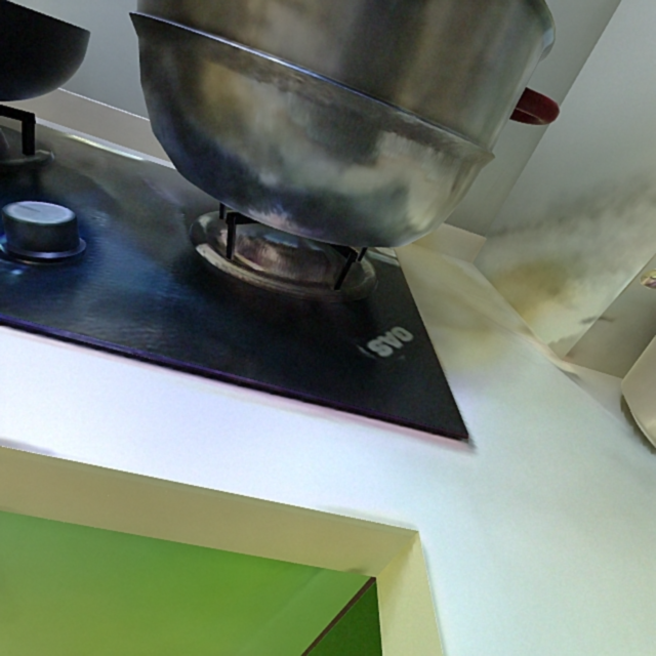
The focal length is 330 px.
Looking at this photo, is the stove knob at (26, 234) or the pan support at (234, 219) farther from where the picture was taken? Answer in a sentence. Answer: The more distant is the pan support.
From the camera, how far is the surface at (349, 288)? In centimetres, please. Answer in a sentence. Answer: That's 34.8 cm.
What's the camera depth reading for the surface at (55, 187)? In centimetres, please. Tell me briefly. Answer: Looks like 33.2 cm.
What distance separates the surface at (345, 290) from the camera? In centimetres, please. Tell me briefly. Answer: About 33.1 cm.
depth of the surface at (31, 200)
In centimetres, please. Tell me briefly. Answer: About 29.5 cm.
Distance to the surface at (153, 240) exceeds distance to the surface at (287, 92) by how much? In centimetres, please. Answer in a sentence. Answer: It's 11.2 cm deeper.
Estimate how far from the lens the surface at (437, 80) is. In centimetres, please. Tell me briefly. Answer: 19.7 cm or so.
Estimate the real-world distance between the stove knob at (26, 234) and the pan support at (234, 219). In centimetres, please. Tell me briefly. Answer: 14.0 cm or so.
